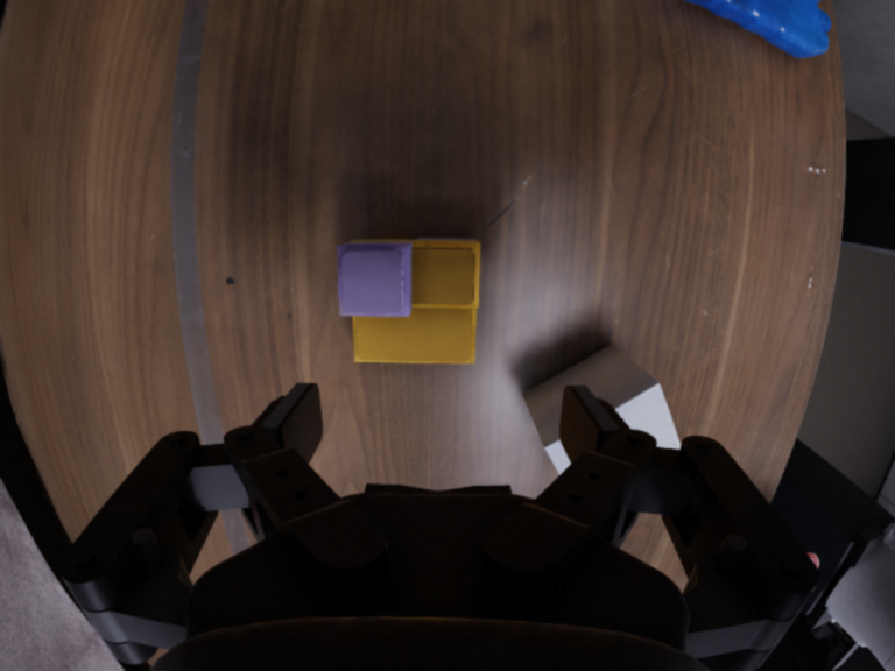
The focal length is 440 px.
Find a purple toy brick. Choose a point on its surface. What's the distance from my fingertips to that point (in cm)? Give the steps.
Where the fingertips would meet: pixel (441, 404), depth: about 15.5 cm
Purple toy brick: pixel (383, 273), depth: about 18.2 cm
Forward = object depth - fingertip depth = 18.2 - 15.5 = 2.7 cm
Right of the fingertips: about -2.5 cm
Down from the fingertips: about -5.1 cm
Distance = sqrt(forward^2 + right^2 + down^2) = sqrt(2.7^2 + (-2.5)^2 + (-5.1)^2) = 6.3 cm
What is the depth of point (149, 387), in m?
0.26
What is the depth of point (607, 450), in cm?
9.8
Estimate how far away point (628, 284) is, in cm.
24.7
